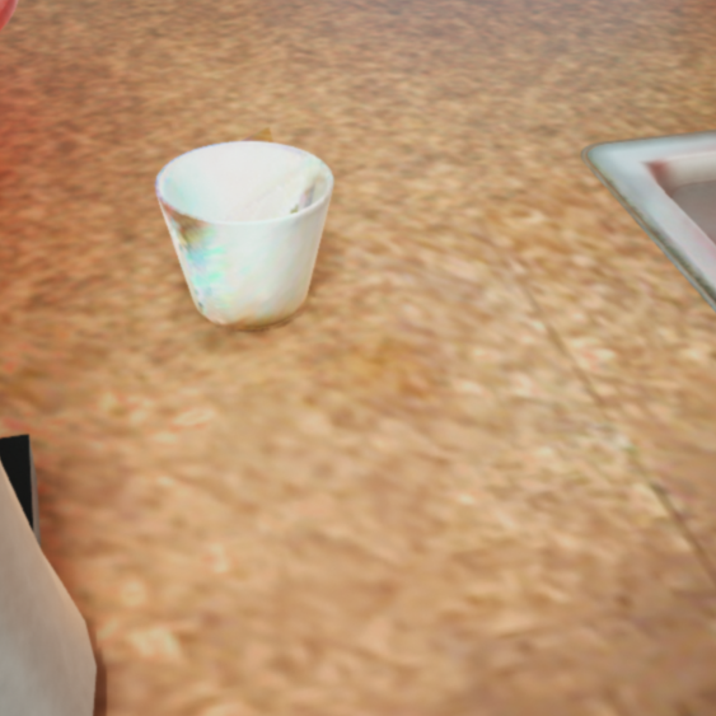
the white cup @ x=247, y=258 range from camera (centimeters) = 39.5
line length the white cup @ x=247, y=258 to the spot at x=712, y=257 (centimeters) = 18.2
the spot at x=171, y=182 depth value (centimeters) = 41.7
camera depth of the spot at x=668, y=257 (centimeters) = 46.4
